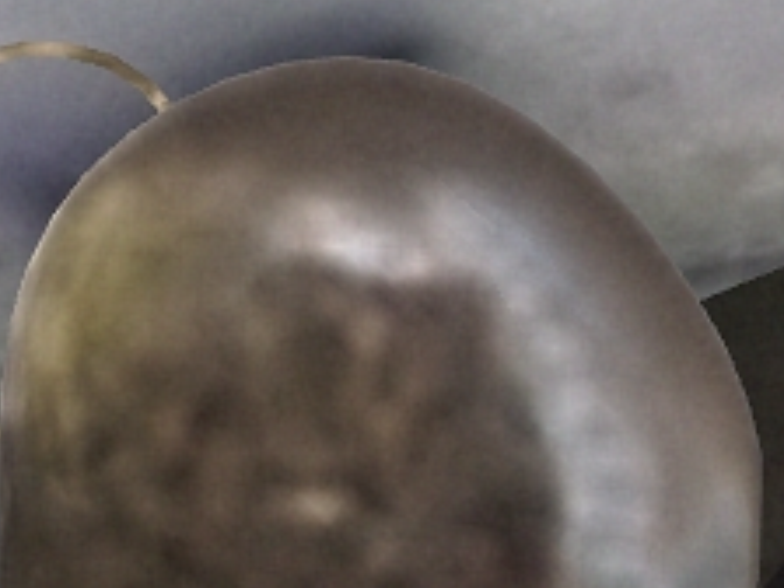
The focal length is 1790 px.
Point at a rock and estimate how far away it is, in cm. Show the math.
Location: (558, 516)
Endpoints: (0, 395), (744, 395)
Size in the image = 744 − 0 = 744 px
Physical size ≈ 6.4 cm
Depth = focal length × physical size ÷ size in the image = 1790 × 6.4 ÷ 744 = 15.4 cm
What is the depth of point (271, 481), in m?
0.143
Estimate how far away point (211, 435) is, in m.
0.143
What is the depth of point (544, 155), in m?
0.153
